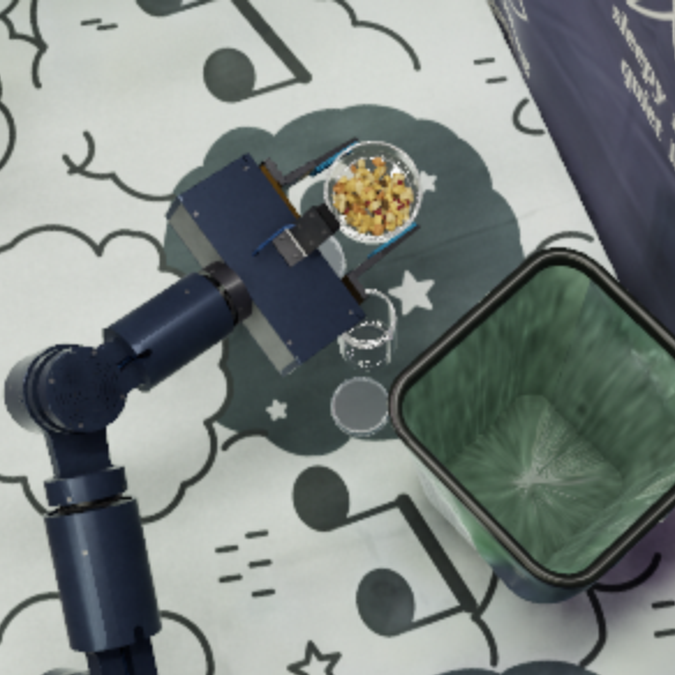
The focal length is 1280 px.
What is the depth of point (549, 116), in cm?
140.6
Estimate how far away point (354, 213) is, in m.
1.08
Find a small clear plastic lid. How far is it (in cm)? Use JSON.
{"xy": [361, 410], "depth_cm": 132.2}
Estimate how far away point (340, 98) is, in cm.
142.0
